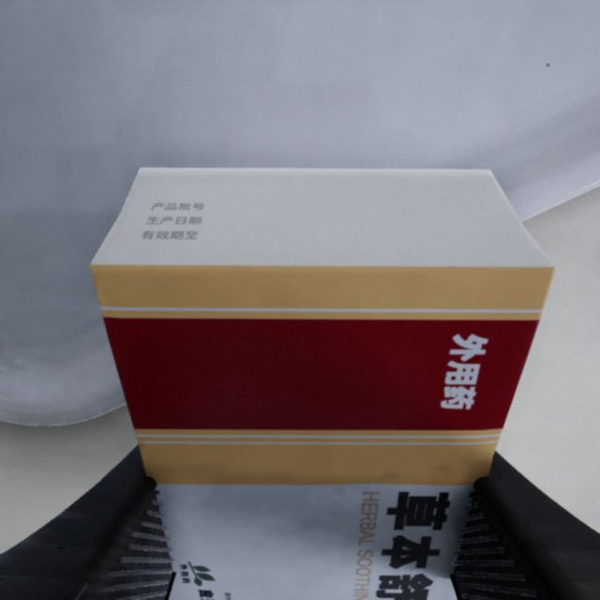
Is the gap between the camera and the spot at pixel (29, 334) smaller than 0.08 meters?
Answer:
no
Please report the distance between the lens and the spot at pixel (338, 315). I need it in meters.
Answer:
0.079 meters
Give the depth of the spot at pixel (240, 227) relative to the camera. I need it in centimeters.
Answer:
8.2 centimeters
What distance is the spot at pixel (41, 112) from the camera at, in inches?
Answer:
5.0 inches
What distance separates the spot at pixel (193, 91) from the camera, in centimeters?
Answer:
12.9 centimeters
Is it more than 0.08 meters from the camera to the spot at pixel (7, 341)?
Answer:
yes
